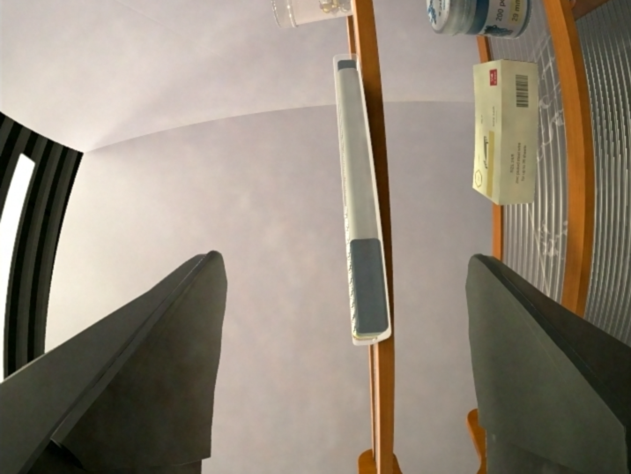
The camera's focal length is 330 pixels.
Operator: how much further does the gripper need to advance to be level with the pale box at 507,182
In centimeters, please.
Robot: I'd say 14.6cm.
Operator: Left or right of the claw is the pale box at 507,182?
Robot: Right, as far as I can tell.
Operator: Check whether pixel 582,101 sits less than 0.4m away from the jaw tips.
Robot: yes
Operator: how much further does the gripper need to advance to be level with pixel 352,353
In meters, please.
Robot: I'd say 0.284m.
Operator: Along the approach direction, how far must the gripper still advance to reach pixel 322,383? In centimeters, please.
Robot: About 25.8cm.
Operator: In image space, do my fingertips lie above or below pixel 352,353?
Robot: In the photo, the fingertips are above pixel 352,353.
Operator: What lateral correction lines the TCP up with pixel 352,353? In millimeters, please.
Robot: 19mm to the right, more or less.
